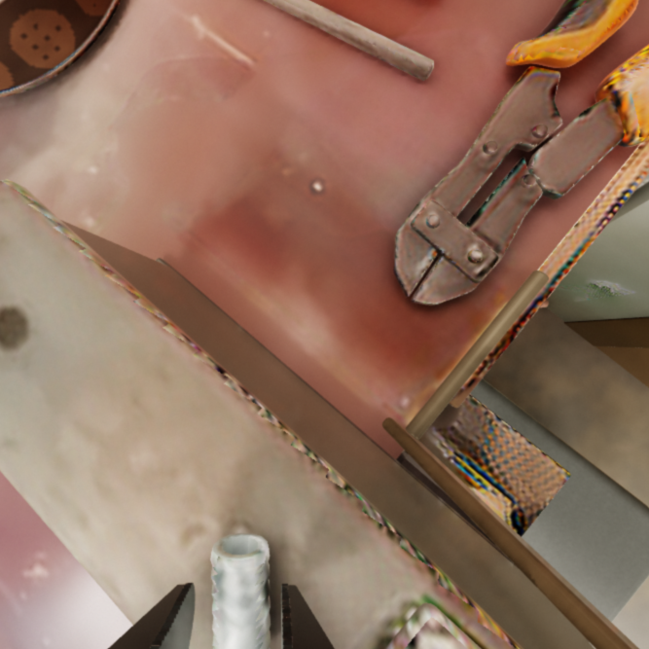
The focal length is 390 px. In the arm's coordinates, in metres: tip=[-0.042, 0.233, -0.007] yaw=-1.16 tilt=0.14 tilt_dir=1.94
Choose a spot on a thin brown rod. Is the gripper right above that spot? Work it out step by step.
Thin brown rod: pixel (551, 581)
Where the gripper would land: (244, 580)
Error right in the picture: about 0.053 m
Error up in the picture: about 0.000 m
Picture right, in the arm's axes = (cos(yaw), sin(yaw)) = (cos(-1.16), sin(-1.16)) = (0.399, -0.917)
Picture up, in the arm's axes = (-sin(yaw), cos(yaw)) = (0.917, 0.399)
Move = error right * picture right + error up * picture up = 0.053 * (0.399, -0.917) + 0.000 * (0.917, 0.399) = (0.021, -0.049) m
Goal = tip + move = (-0.042, 0.233) + (0.021, -0.049) = (-0.021, 0.184) m
Length of the move = sqrt(0.021^2 + (-0.049)^2) = 0.053 m
Lined up (within 0.02 m)? 0.053 >= 0.02, so no
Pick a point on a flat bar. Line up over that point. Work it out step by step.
Flat bar: pixel (371, 41)
Where the gripper would land: (244, 580)
Error right in the picture: about 0.036 m
Error up in the picture: about 0.174 m
Picture right, in the arm's axes = (cos(yaw), sin(yaw)) = (cos(-1.16), sin(-1.16)) = (0.399, -0.917)
Picture up, in the arm's axes = (-sin(yaw), cos(yaw)) = (0.917, 0.399)
Move = error right * picture right + error up * picture up = 0.036 * (0.399, -0.917) + 0.174 * (0.917, 0.399) = (0.174, 0.036) m
Goal = tip + move = (-0.042, 0.233) + (0.174, 0.036) = (0.132, 0.269) m
Length of the move = sqrt(0.174^2 + 0.036^2) = 0.178 m
Lined up before the move (within 0.02 m)? 0.178 >= 0.02, so no
